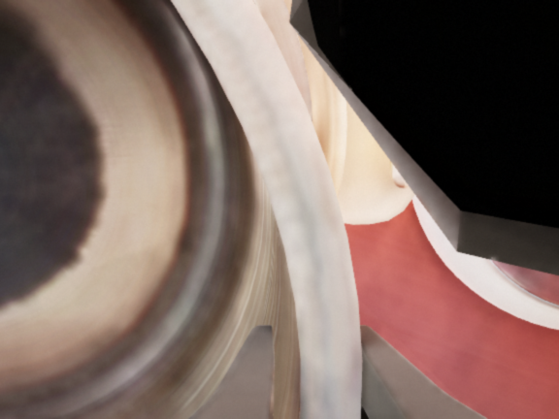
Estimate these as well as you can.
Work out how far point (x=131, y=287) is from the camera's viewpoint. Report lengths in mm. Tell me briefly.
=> The depth of point (x=131, y=287) is 259 millimeters.
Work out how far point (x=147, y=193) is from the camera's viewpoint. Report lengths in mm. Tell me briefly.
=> The depth of point (x=147, y=193) is 250 millimeters.
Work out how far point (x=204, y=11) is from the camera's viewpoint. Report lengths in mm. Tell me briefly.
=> The depth of point (x=204, y=11) is 101 millimeters.
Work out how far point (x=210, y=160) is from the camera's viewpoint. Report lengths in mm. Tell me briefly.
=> The depth of point (x=210, y=160) is 240 millimeters.
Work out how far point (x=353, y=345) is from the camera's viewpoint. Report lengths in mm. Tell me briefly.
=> The depth of point (x=353, y=345) is 117 millimeters.
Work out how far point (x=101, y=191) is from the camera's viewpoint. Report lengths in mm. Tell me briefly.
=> The depth of point (x=101, y=191) is 249 millimeters.
